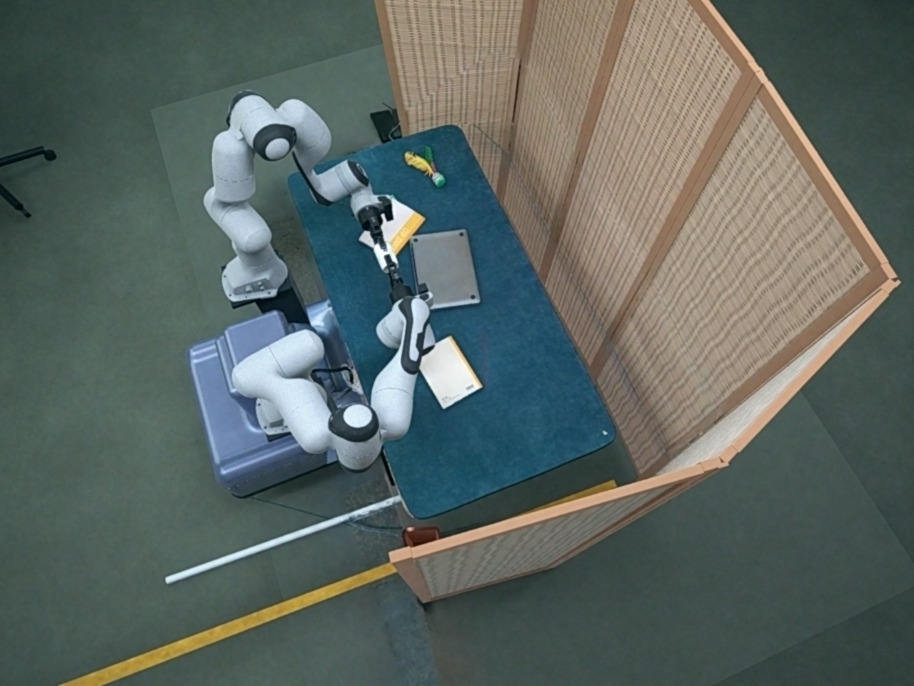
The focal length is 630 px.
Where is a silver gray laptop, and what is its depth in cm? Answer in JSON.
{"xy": [444, 249], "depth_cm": 226.0}
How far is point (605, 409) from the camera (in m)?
2.038
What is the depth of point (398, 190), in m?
2.382
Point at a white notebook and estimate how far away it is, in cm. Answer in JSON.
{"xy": [453, 375], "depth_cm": 207.3}
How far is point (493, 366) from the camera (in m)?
2.098
